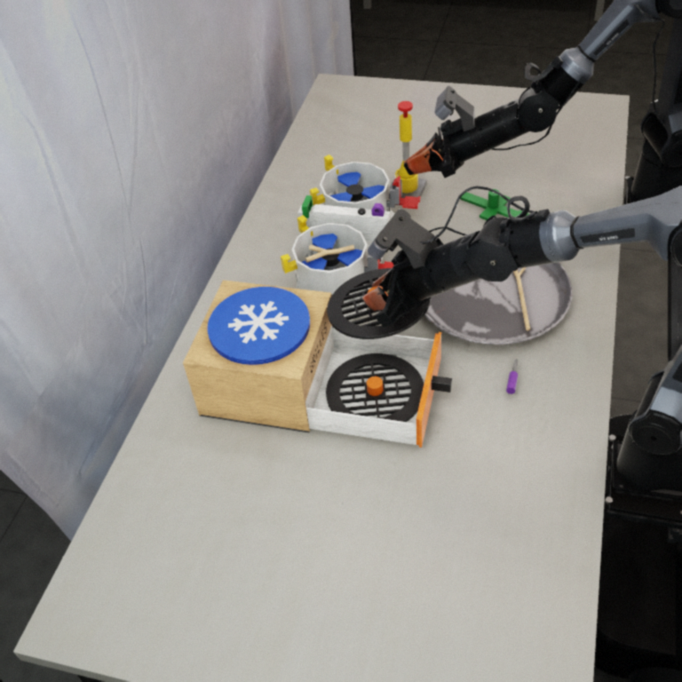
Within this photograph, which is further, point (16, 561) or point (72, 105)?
point (16, 561)

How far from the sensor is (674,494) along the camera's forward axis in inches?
43.43

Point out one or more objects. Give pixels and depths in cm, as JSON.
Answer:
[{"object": "cabinet", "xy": [302, 404], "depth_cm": 120.0}, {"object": "grille", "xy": [405, 368], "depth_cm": 130.2}]

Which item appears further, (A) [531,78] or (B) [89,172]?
(A) [531,78]

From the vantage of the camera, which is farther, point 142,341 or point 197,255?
point 197,255

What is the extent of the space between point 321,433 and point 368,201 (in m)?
0.435

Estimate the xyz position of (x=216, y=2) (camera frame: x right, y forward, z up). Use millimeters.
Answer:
(-225, 1526, 611)

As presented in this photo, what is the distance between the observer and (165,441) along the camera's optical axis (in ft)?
4.120

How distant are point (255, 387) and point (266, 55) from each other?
0.920 meters

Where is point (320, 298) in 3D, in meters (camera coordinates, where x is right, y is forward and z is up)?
(-0.031, 1.265, 0.063)

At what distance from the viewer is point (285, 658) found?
3.342ft

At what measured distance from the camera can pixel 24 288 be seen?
3.551ft

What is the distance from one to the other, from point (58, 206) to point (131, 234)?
0.704 feet

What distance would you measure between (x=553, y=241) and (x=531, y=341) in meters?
0.429

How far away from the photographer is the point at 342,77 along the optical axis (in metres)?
1.936

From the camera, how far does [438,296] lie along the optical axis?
1423 millimetres

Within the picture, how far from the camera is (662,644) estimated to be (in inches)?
61.19

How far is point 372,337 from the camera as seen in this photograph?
114.2 cm
